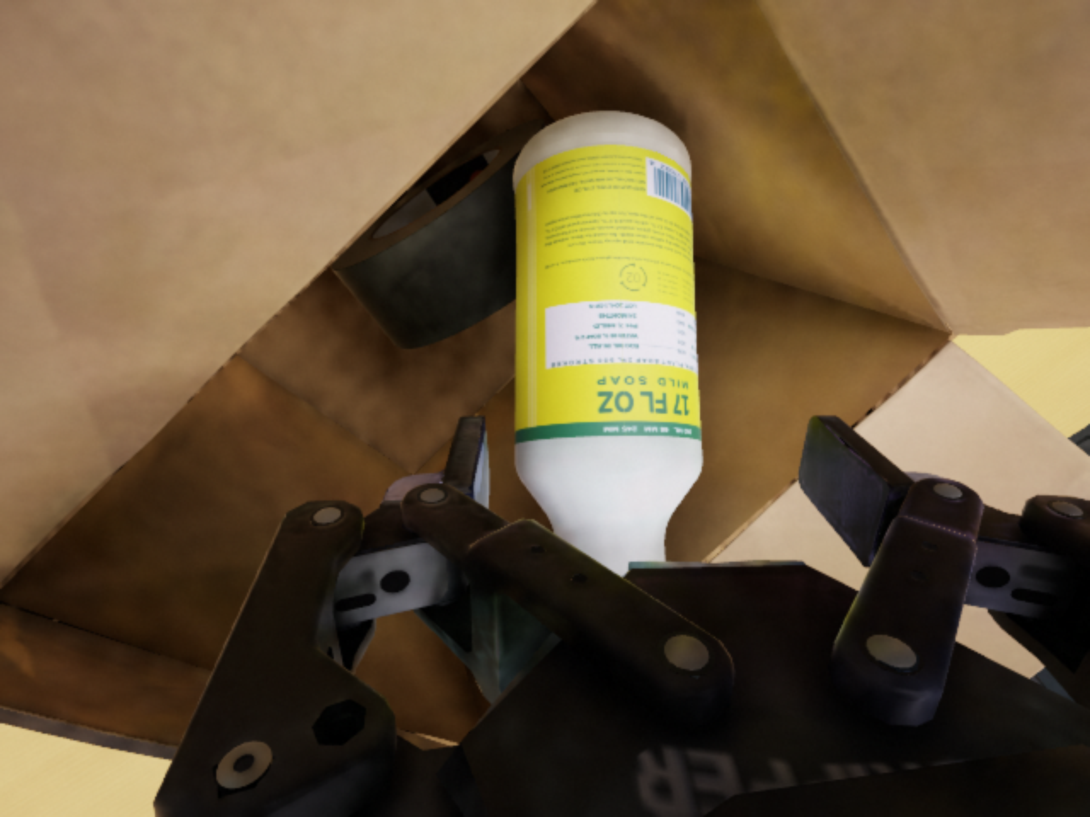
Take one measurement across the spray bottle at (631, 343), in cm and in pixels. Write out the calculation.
Physical span ≈ 6.3 cm
Endpoints: (516, 344), (696, 343)
Span in the image = √((696 - 516)² + (344 - 343)²) = 180 px
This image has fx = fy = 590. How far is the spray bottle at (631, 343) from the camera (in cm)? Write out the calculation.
Distance = focal length × physical span / span in the image = 590 × 6.3 / 180 = 20.6 cm
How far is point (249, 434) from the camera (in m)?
0.294
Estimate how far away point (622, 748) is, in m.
0.068
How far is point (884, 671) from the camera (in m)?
0.071
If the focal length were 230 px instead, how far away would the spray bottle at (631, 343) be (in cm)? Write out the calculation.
Distance = focal length × physical span / span in the image = 230 × 6.3 / 180 = 8.1 cm
